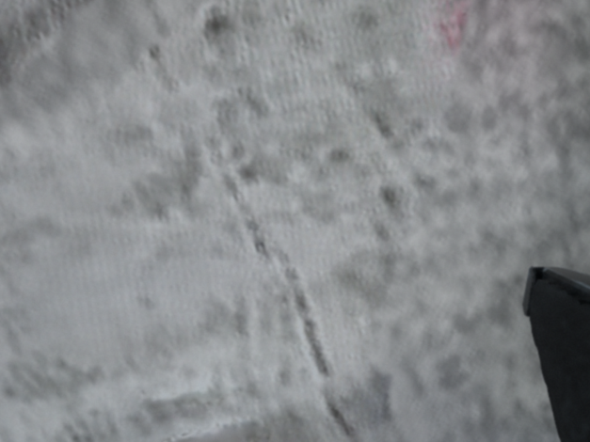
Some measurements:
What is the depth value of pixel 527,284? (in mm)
roughly 80 mm
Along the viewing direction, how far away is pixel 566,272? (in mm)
roughly 75 mm
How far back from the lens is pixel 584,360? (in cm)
roughly 6.4 cm
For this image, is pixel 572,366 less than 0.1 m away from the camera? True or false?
true
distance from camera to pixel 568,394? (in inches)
roughly 2.7 in
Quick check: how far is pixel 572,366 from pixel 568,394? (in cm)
roughly 0.3 cm
